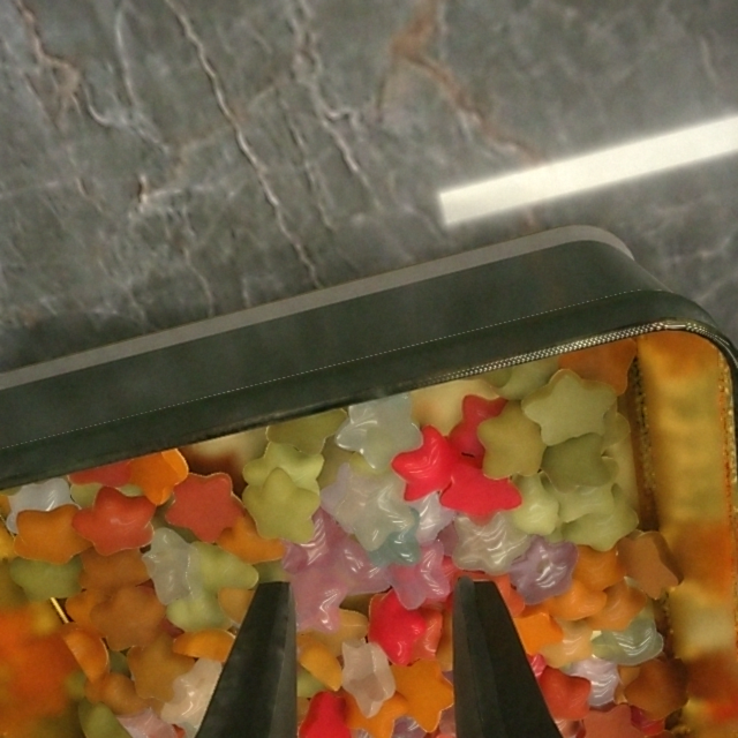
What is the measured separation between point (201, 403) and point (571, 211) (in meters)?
0.090

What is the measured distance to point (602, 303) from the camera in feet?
0.378

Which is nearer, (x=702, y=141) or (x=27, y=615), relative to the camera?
(x=702, y=141)

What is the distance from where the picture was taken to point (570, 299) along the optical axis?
0.122 meters

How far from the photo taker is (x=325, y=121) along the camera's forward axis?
0.483 ft

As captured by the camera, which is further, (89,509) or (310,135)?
(89,509)

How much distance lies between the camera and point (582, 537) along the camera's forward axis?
18.2 centimetres

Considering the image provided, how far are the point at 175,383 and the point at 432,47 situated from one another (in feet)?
0.275

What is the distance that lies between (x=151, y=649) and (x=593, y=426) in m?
0.128

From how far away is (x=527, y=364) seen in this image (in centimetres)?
16.1

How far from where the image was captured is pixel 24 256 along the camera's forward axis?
0.521 feet

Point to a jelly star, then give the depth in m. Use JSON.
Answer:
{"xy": [644, 567], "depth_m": 0.185}

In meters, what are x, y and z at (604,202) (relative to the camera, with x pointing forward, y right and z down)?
(0.155, 0.052, -0.036)

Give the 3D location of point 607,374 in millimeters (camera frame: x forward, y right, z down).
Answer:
(160, 54, 1)

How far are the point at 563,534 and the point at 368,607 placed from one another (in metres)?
0.058

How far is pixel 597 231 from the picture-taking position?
6.05 inches

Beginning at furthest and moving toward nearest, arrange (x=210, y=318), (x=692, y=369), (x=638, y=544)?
(x=638, y=544) → (x=210, y=318) → (x=692, y=369)

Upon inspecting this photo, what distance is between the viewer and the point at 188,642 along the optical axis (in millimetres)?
181
